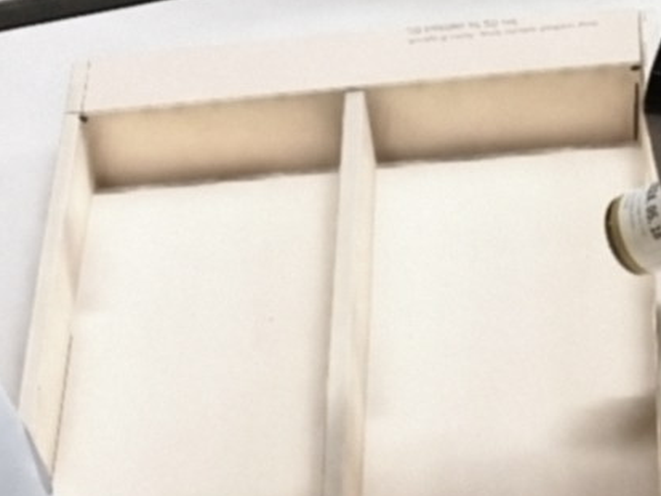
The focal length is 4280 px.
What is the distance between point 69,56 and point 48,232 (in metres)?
0.152

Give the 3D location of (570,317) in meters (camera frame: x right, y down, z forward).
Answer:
(0.069, 0.020, 1.229)

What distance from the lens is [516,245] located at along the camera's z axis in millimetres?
1264

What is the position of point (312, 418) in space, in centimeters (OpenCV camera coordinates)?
(-0.5, 4.8, 120.2)

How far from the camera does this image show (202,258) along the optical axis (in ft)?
4.195

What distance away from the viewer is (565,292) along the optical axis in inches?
48.82

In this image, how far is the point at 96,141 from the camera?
131.1 centimetres

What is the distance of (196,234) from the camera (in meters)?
1.290

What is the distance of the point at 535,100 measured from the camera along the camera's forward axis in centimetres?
130.0

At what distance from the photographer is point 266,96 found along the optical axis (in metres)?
1.303

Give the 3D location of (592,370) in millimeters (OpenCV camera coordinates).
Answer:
(74, 34, 1205)

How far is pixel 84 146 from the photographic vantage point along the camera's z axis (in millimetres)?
1308

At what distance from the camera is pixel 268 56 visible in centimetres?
132.1
